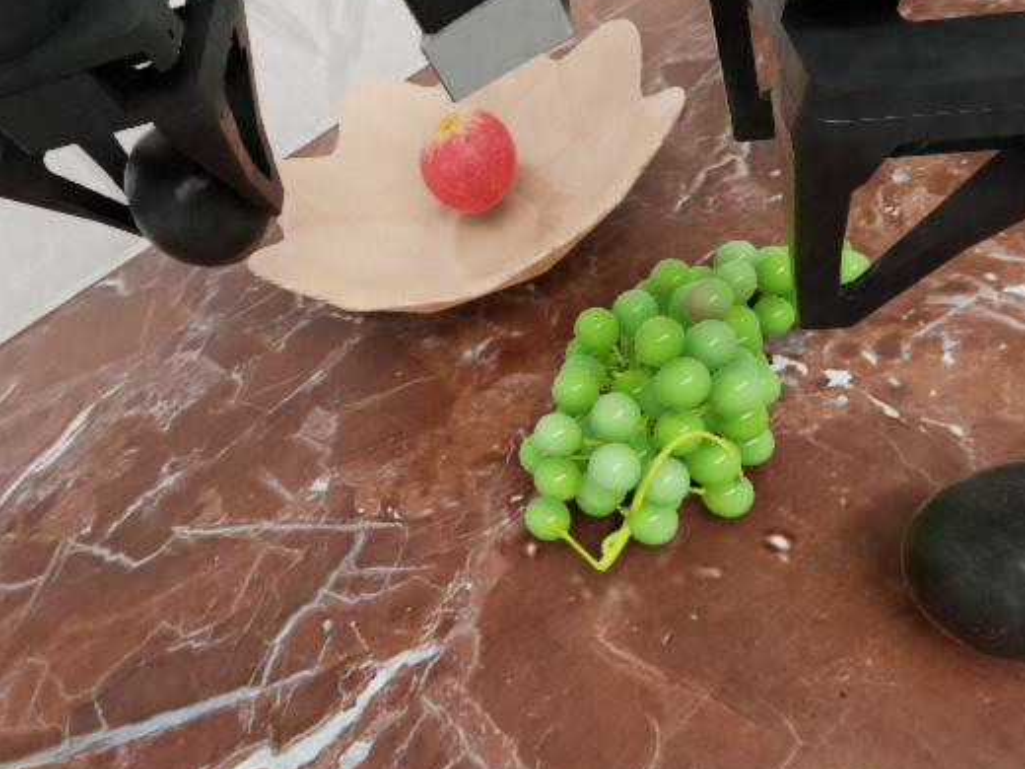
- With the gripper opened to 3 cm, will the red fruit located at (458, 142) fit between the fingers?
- No
